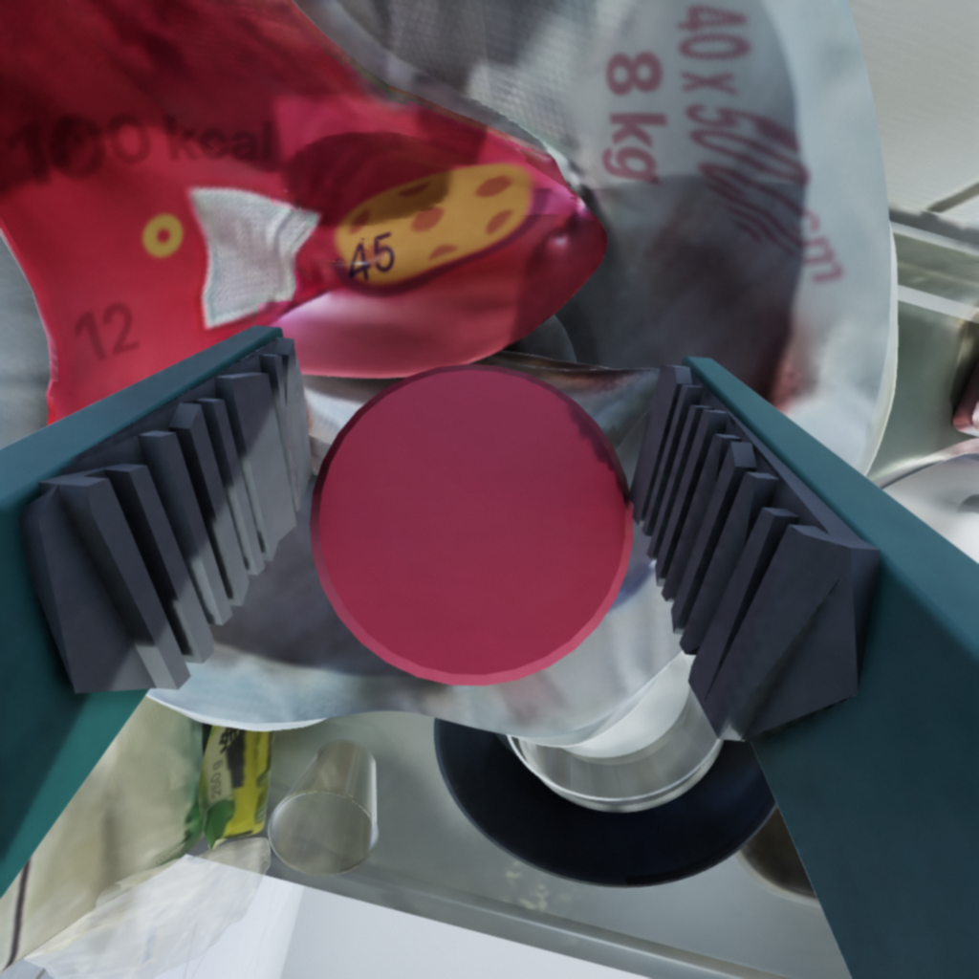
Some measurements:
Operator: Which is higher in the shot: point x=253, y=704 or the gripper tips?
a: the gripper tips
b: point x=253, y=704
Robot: a
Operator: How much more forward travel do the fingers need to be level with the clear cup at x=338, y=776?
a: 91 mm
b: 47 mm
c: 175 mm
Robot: a
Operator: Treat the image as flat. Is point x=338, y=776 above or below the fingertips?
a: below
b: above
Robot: a
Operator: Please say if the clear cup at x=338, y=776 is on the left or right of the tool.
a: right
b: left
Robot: b
